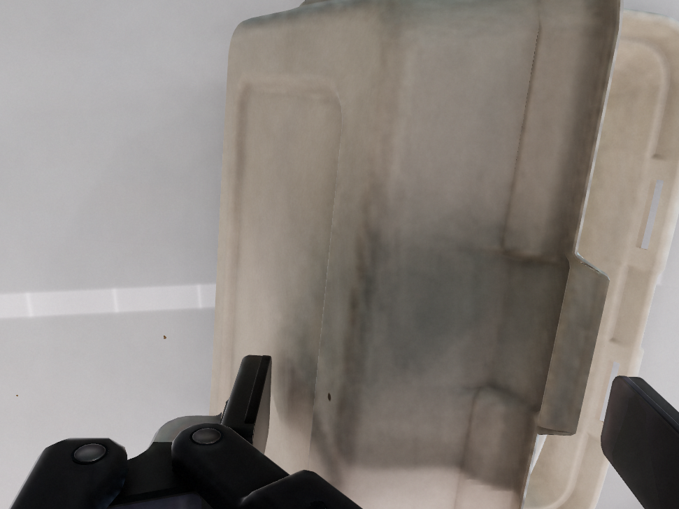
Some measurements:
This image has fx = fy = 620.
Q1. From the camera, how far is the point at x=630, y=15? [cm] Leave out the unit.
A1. 23.3

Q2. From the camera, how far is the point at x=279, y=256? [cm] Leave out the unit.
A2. 15.6

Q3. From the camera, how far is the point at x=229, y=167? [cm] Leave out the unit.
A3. 18.9

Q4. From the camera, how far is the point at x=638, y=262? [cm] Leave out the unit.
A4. 26.9

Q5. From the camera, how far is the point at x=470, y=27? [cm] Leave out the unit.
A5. 9.9

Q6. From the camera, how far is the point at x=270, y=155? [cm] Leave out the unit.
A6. 16.1

